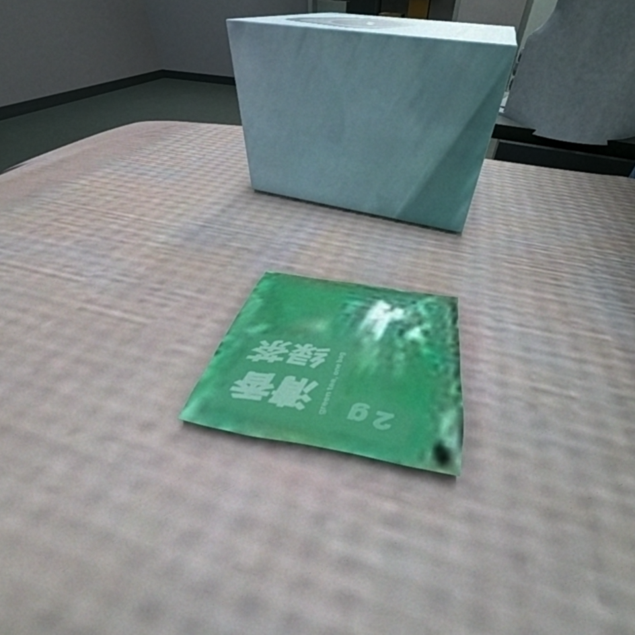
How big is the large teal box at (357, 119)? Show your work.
True size ≈ 15.8 cm
Opposite edges: (240, 110), (492, 130)
Size in pixels = sqrt((492 - 240)^2 + (130 - 110)^2) = 253 px
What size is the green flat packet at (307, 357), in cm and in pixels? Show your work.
True size ≈ 10.0 cm
Opposite edges: (222, 341), (461, 387)
Size in pixels = sqrt((461 - 222)^2 + (387 - 341)^2) = 243 px
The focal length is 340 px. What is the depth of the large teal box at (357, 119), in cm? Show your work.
Distance = focal length * true size / size in pixels = 340 * 15.8 / 253 = 21.2 cm
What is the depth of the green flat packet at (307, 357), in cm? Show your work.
Distance = focal length * true size / size in pixels = 340 * 10.0 / 243 = 14.0 cm
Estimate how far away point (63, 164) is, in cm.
28.6
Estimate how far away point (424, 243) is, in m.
0.222
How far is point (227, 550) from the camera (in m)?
0.097
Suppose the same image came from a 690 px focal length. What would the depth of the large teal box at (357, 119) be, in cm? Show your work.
Distance = focal length * true size / size in pixels = 690 * 15.8 / 253 = 43.1 cm
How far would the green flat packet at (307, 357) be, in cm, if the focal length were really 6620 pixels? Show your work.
Distance = focal length * true size / size in pixels = 6620 * 10.0 / 243 = 272.4 cm
